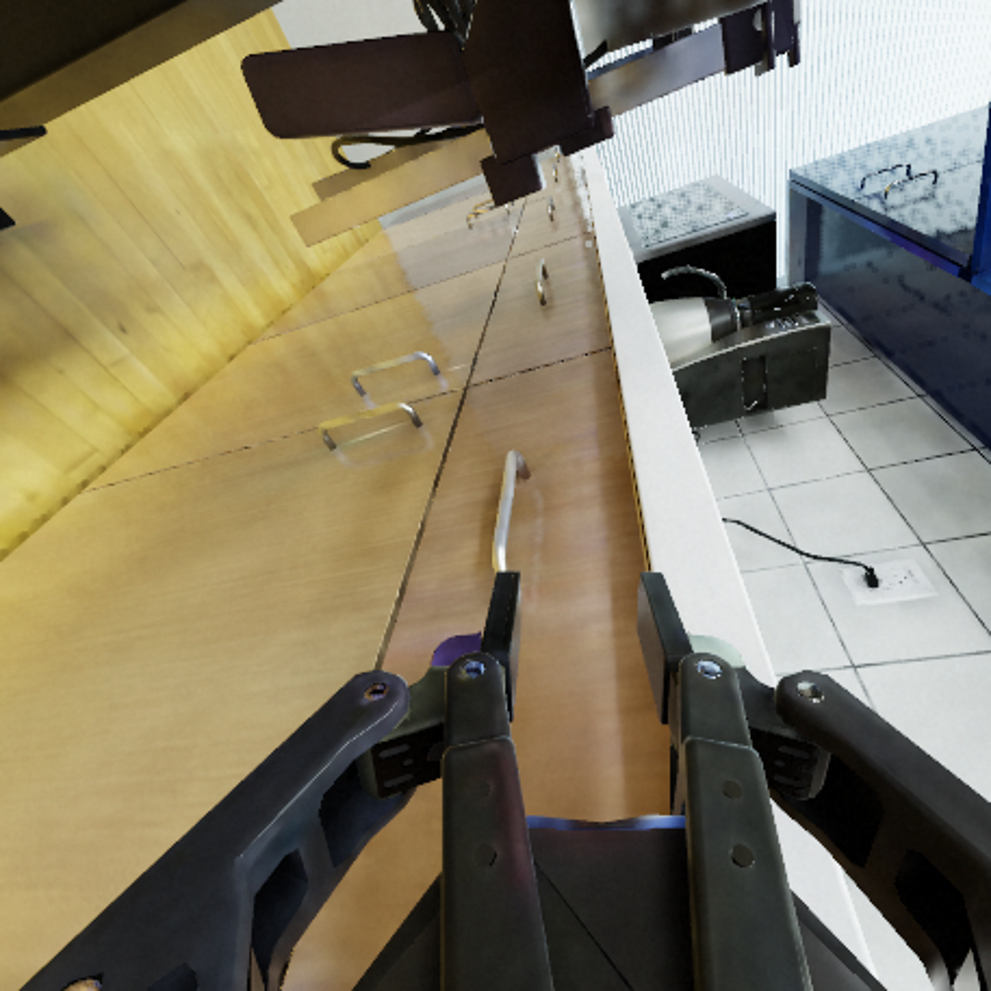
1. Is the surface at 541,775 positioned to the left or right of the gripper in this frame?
Left
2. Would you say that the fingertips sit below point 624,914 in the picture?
No
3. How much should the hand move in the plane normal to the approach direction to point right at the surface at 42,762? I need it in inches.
12.9 inches left and 7.1 inches down
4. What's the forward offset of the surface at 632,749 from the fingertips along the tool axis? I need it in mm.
Approx. 20 millimeters
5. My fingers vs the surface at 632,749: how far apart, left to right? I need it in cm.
2.5 centimeters right
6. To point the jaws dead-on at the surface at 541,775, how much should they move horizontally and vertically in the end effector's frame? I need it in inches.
0.5 inches left and 4.0 inches down
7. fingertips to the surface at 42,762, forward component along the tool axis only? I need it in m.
Approx. 0.087 meters
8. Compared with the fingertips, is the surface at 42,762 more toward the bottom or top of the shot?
Bottom
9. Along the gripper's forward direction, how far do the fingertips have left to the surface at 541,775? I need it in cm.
Approx. 1.9 centimeters
